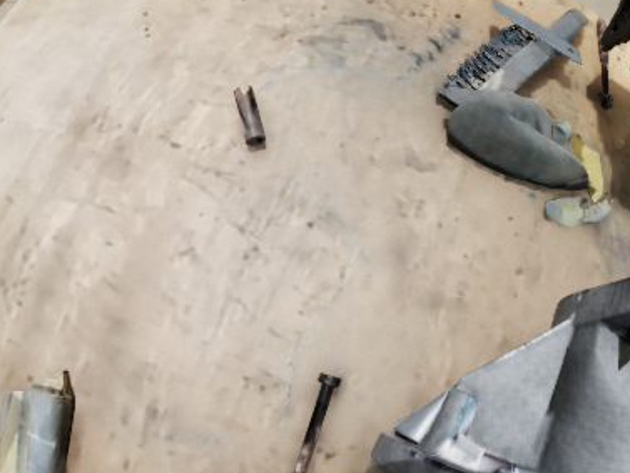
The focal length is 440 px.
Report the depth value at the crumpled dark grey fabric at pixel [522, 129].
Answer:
10.3 in
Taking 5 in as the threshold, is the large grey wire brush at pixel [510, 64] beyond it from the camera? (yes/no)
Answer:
yes
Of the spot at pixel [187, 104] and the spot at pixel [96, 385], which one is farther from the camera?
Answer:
the spot at pixel [187, 104]
